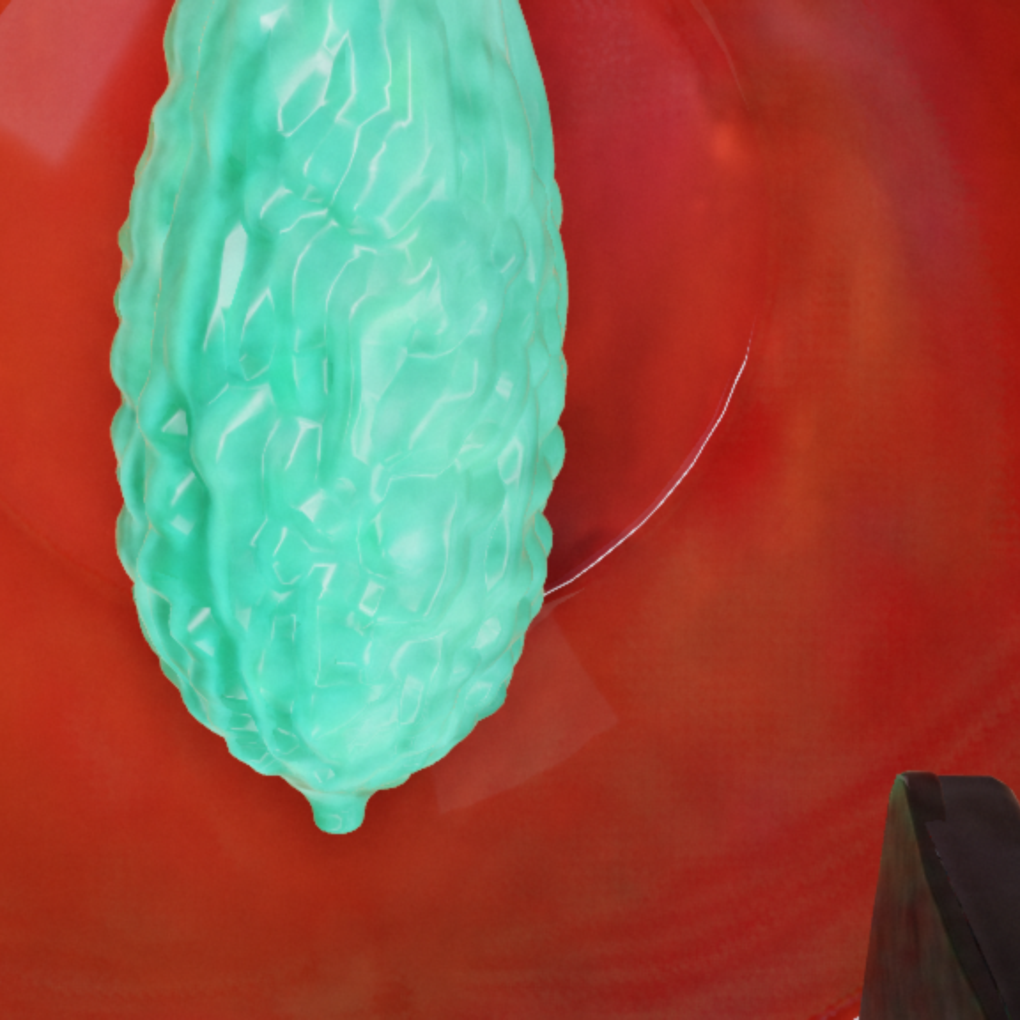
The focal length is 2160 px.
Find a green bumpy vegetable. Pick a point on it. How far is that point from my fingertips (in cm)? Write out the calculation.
Where the fingertips would meet: at (322, 855), depth ≈ 12.8 cm
Green bumpy vegetable: at (305, 216), depth ≈ 17.8 cm
Forward = object depth − fingertip depth = 17.8 − 12.8 = 5.0 cm
Right of the fingertips ≈ -0.2 cm
Down from the fingertips ≈ -4.5 cm
Distance = √(forward² + right² + down²) = √(5.0² + (-0.2)² + (-4.5)²) = 6.7 cm
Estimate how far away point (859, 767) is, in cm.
21.1
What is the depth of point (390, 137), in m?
0.176
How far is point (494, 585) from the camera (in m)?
0.195
